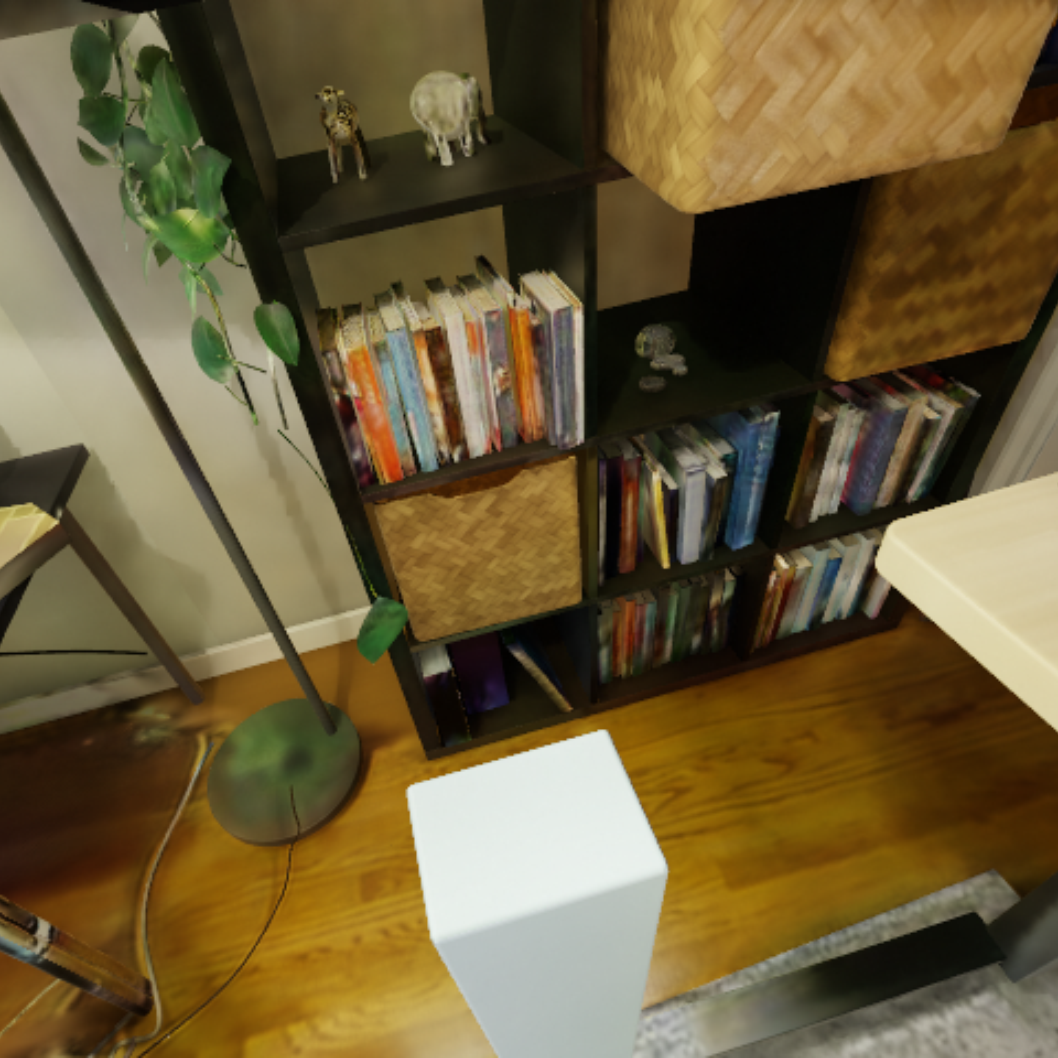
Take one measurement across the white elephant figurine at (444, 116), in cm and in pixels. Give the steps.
Real span ≈ 7.8 cm
Edges: (421, 125), (482, 104)
Apparent span = √((482 - 421)² + (125 - 104)²) = 65 px
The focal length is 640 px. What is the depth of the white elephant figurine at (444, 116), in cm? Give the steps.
Depth = focal length × real span / apparent span = 640 × 7.8 / 65 = 76.8 cm
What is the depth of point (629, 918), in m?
0.313
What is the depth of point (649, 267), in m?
1.214
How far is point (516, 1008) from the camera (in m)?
0.376
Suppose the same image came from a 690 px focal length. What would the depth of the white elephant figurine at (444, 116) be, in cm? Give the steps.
Depth = focal length × real span / apparent span = 690 × 7.8 / 65 = 82.8 cm
